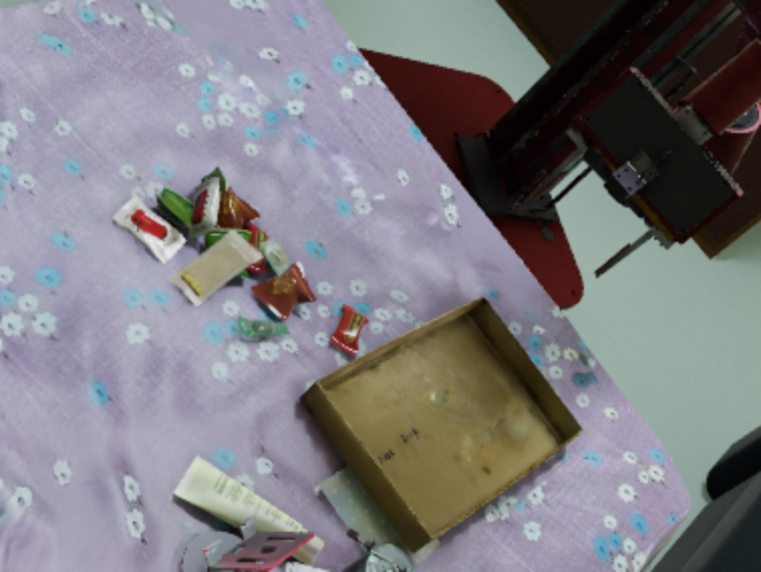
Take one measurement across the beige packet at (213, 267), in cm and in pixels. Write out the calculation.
Physical size ≈ 8.8 cm
Edge pixels: (183, 291), (247, 243)
Size in the image = sqrt((247 - 183)^2 + (291 - 243)^2) = 80 px
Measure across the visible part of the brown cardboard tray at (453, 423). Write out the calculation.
Physical size ≈ 20.9 cm
Edge pixels: (388, 342), (499, 493)
Size in the image = sqrt((499 - 388)^2 + (493 - 342)^2) = 187 px
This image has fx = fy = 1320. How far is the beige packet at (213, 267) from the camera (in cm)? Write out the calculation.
Distance from the camera = focal length * physical size / size in the image = 1320 * 8.8 / 80 = 145.2 cm
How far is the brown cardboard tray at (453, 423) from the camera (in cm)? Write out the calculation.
Distance from the camera = focal length * physical size / size in the image = 1320 * 20.9 / 187 = 147.5 cm
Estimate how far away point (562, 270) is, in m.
2.432
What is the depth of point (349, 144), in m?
1.669
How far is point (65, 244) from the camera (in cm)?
133.4
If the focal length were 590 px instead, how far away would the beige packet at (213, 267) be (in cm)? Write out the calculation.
Distance from the camera = focal length * physical size / size in the image = 590 * 8.8 / 80 = 64.9 cm
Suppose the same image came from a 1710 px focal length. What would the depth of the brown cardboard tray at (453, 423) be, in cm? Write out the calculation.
Distance from the camera = focal length * physical size / size in the image = 1710 * 20.9 / 187 = 191.1 cm
